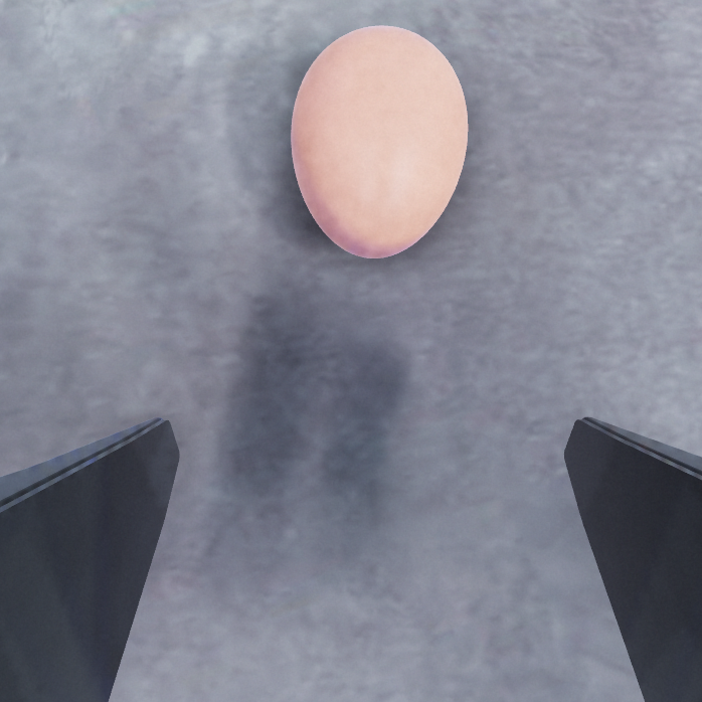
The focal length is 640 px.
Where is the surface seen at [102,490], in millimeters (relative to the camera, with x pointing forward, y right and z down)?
(90, -34, 19)

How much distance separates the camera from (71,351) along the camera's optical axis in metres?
0.167

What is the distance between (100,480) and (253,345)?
0.267 feet

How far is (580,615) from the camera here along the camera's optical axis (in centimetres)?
16.0

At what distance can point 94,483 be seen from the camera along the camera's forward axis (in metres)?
0.087

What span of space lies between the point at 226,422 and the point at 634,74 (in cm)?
15.0

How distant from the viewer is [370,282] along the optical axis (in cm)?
17.0

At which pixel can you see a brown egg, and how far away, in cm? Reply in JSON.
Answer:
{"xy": [403, 95], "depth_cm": 13.1}

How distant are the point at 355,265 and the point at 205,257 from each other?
0.132ft

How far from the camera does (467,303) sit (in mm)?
169

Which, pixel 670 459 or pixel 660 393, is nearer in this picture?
pixel 670 459

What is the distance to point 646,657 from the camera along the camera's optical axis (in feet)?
0.311

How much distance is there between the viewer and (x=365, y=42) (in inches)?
5.35

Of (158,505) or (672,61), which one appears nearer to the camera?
(158,505)

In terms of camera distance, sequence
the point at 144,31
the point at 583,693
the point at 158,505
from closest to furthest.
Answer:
1. the point at 158,505
2. the point at 583,693
3. the point at 144,31

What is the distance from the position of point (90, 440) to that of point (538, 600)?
0.118 m

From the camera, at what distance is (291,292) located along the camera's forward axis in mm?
169

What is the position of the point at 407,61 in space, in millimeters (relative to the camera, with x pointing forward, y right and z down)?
(133, 12, -62)
